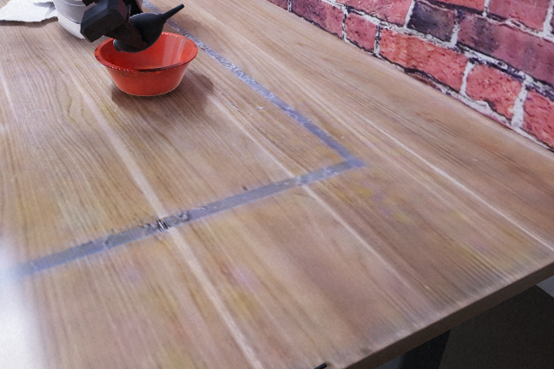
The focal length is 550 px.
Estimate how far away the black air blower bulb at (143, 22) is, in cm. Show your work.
Real size ≈ 4.8 cm
Edges: (134, 15), (160, 35)
Apparent size = √((160 − 134)² + (35 − 15)²) = 33 px
Depth = focal length × real size ÷ apparent size = 550 × 4.8 ÷ 33 = 80.0 cm
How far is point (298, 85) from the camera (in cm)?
90.1
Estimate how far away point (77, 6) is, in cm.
102.3
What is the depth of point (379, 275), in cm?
53.5
